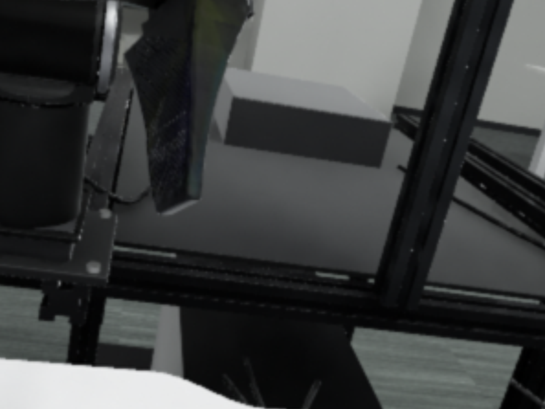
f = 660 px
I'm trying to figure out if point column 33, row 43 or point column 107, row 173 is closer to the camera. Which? point column 33, row 43
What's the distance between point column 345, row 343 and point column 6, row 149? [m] 0.679 m
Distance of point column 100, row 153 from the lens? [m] 0.698 m
